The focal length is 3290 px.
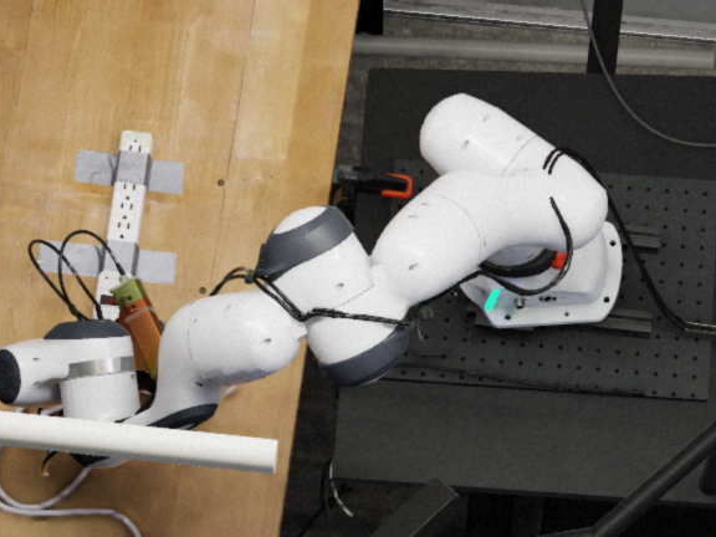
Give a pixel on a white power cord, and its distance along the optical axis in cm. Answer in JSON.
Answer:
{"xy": [16, 509], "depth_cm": 438.2}

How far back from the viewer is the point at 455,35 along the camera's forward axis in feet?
17.814

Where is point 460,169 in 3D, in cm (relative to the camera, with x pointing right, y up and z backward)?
(12.6, 12.1, -403.1)

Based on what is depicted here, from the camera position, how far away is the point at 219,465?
3159 millimetres

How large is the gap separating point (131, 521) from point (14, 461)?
17.8 cm

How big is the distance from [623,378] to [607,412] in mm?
49

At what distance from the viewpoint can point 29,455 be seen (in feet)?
14.486

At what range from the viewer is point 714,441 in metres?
4.017

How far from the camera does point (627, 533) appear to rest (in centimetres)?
494.4

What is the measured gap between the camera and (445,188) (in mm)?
3905

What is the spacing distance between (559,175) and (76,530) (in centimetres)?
86.2

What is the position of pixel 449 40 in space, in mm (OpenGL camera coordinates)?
(150, 373, -5392)

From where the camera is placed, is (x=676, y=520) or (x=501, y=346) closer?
(x=501, y=346)

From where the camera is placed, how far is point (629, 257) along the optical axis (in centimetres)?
441.9

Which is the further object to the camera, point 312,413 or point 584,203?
point 312,413

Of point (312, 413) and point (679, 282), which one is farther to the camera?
point (312, 413)

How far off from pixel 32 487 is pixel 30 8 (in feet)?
2.290

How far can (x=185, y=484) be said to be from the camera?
440.2 cm
